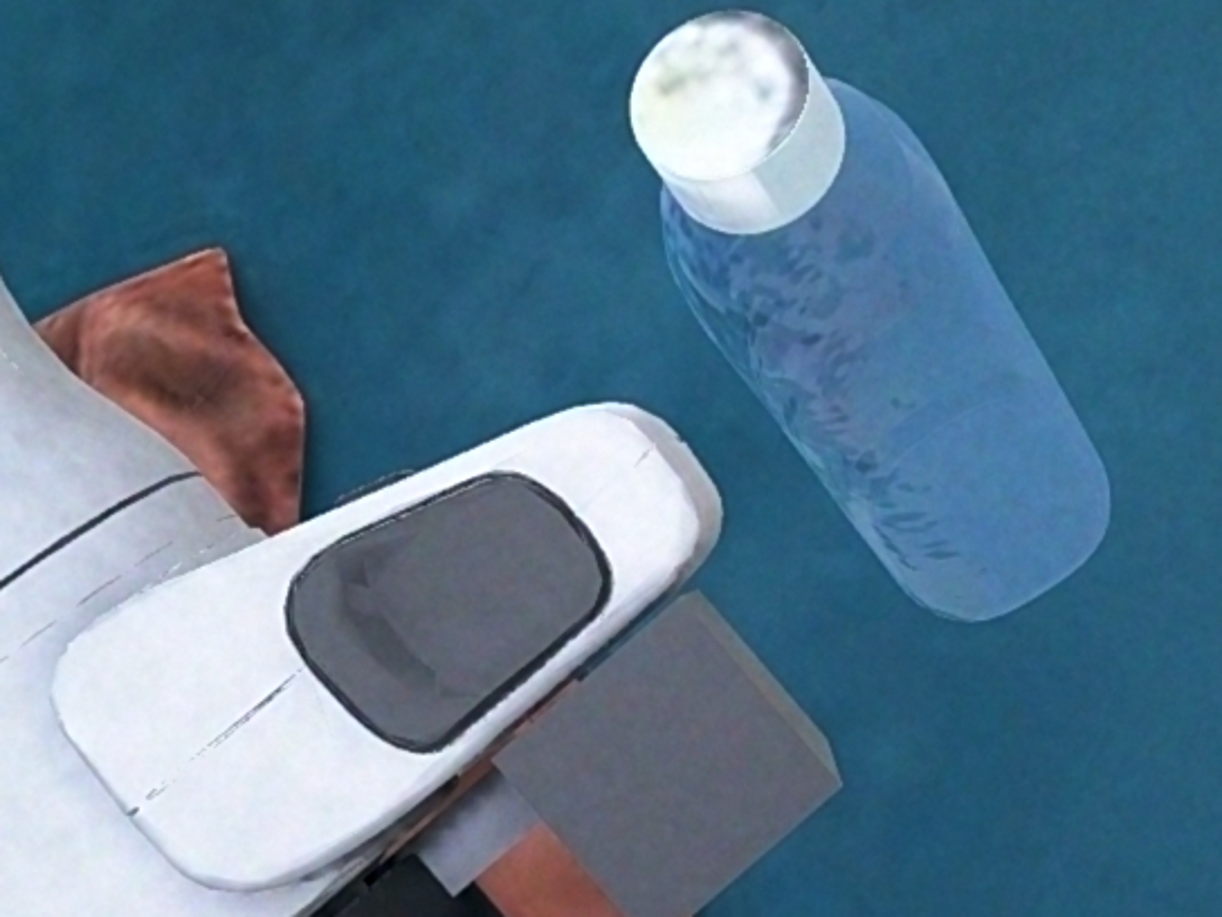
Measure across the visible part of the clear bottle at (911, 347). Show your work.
Actual size ≈ 4.7 cm
Edges: (784, 432), (1003, 287)
Size in pixels = √((1003 - 784)² + (432 - 287)²) = 263 px
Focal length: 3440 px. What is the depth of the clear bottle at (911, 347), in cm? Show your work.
Distance from the camera = focal length · actual size / size in pixels = 3440 · 4.7 / 263 = 61.5 cm
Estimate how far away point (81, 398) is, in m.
0.38
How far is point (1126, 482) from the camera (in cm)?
70.7
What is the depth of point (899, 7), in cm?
76.6
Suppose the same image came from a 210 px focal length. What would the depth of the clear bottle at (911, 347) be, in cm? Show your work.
Distance from the camera = focal length · actual size / size in pixels = 210 · 4.7 / 263 = 3.8 cm
